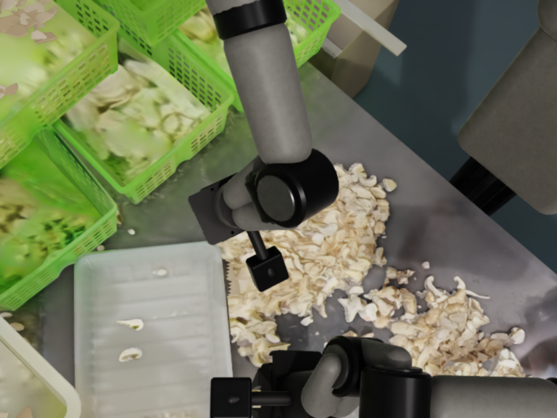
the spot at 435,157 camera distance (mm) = 1772
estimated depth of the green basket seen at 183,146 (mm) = 832
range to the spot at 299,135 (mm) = 550
